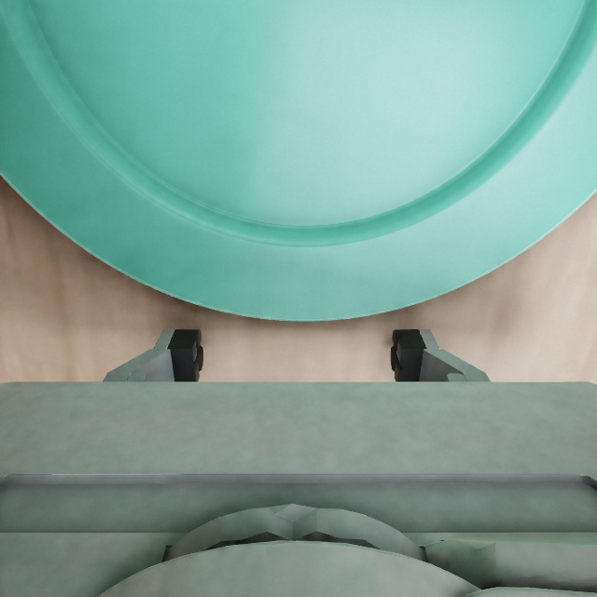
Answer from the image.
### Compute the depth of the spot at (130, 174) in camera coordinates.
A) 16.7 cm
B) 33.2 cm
A

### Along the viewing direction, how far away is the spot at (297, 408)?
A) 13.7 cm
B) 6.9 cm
A

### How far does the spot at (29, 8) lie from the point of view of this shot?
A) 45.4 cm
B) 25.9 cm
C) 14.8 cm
C

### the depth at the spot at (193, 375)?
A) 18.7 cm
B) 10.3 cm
A

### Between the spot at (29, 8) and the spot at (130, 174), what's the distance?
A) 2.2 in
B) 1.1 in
A

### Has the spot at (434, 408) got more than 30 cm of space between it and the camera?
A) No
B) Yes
A

